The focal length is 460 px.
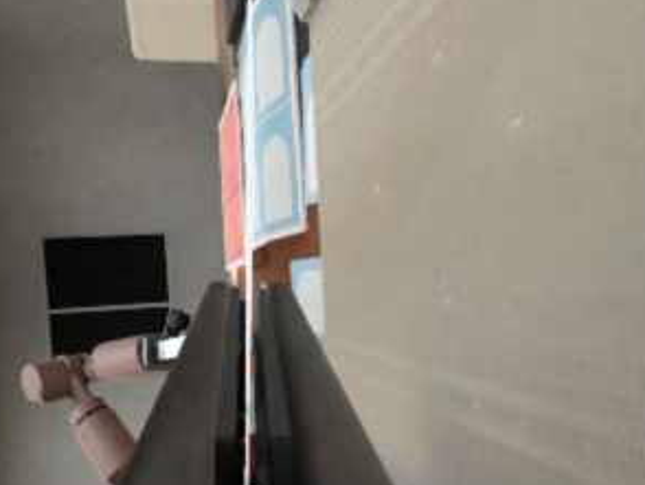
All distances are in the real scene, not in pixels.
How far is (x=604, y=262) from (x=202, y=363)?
132 millimetres

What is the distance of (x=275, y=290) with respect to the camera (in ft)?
0.273

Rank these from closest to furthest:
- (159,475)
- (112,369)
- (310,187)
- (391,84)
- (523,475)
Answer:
(159,475), (523,475), (391,84), (310,187), (112,369)

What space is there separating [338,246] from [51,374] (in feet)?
1.809

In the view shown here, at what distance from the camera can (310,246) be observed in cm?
52.9

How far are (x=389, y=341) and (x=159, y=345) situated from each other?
389 millimetres

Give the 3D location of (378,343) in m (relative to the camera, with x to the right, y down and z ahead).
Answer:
(0.032, 0.062, 0.277)

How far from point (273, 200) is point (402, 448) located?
15.08 inches

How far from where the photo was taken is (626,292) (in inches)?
5.46

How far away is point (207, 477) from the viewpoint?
3.4cm

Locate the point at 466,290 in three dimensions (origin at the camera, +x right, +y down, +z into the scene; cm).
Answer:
(5.8, 2.2, 20.2)

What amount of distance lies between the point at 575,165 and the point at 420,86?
0.326 ft

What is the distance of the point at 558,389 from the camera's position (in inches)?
6.21

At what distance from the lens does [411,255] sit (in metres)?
0.243

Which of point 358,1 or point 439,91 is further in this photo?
point 358,1

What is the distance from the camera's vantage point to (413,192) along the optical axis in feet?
0.791

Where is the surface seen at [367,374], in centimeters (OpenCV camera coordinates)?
(2.7, 8.5, 29.2)

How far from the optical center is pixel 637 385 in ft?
0.441

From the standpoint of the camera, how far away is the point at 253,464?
1643 millimetres

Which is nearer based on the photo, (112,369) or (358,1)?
(358,1)

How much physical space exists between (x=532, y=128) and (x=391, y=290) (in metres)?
0.115

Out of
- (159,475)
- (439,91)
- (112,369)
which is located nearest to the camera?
(159,475)

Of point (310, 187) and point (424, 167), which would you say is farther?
point (310, 187)
